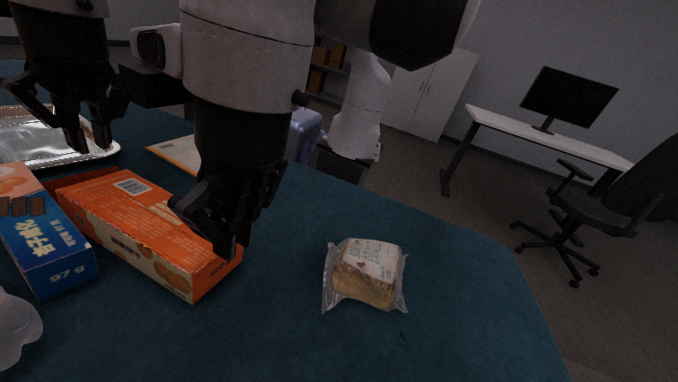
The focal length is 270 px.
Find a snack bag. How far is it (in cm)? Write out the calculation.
Position in the image: (360, 267)
Edge pixels: (323, 276), (402, 276)
Span in pixels = 402 − 323 = 79 px
Real span ≈ 11.2 cm
Distance from the camera = focal length × real span ÷ span in pixels = 270 × 11.2 ÷ 79 = 38.3 cm
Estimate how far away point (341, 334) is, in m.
0.33
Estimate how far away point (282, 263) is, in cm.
39.9
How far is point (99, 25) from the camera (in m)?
0.31
